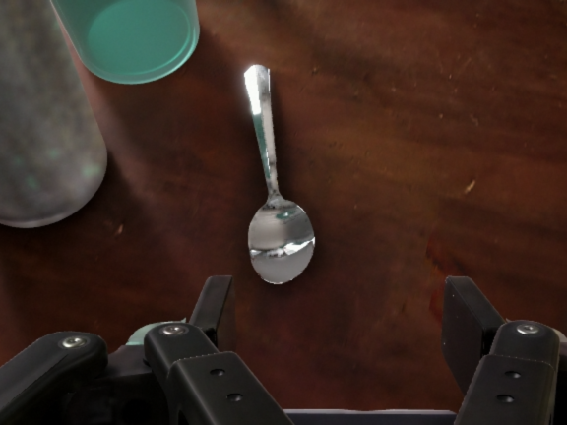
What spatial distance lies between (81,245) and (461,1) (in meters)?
0.243

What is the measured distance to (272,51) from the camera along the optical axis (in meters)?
0.382

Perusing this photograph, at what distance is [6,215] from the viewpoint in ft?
1.057

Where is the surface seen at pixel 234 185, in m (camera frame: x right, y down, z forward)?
(-0.024, -0.013, 0.343)

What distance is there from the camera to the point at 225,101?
0.367 meters

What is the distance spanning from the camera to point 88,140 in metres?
0.317

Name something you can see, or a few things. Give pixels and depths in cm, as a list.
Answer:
- spoon [285, 246]: 32.4 cm

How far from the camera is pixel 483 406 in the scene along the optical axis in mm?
100

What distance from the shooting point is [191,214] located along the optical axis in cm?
33.6

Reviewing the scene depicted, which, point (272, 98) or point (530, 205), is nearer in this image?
point (530, 205)

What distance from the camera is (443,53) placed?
376mm

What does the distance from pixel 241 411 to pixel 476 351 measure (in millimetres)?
70

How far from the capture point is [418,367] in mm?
296

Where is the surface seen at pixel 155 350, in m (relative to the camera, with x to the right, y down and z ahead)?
(-0.024, 0.026, 0.131)

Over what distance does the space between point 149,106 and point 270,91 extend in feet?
0.208

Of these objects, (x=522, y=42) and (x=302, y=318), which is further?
(x=522, y=42)

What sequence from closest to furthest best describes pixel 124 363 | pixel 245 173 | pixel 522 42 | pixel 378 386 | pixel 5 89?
pixel 124 363, pixel 5 89, pixel 378 386, pixel 245 173, pixel 522 42

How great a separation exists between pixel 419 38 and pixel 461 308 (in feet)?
0.816
